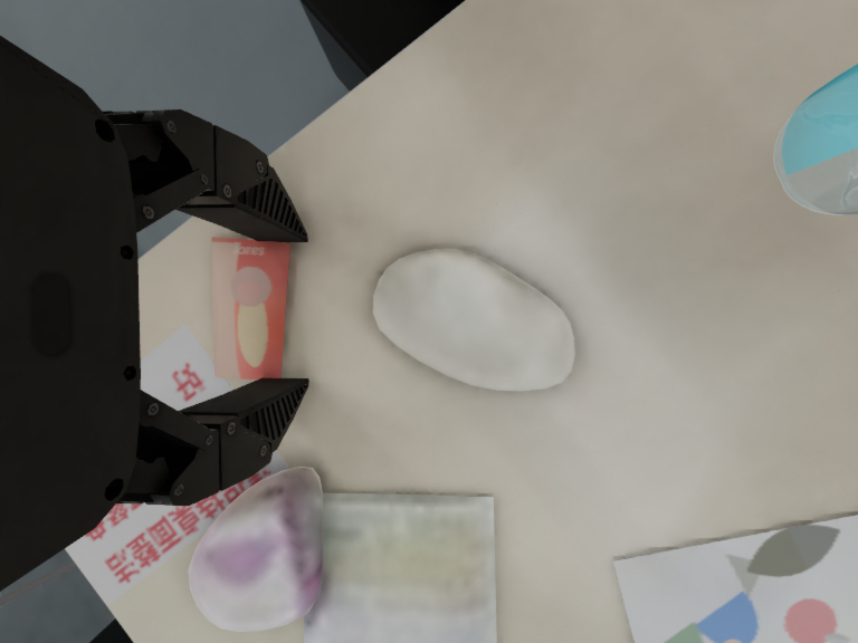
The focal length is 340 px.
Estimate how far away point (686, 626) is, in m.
0.18
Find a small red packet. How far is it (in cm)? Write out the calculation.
Position in the image: (264, 271)
Opposite edges: (250, 240), (250, 379)
Apparent size = 379 - 240 = 139 px
Real size: about 7.8 cm
Depth = focal length * real size / apparent size = 340 * 7.8 / 139 = 19.1 cm
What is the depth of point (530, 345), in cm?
17.4
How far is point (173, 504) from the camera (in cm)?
10.0
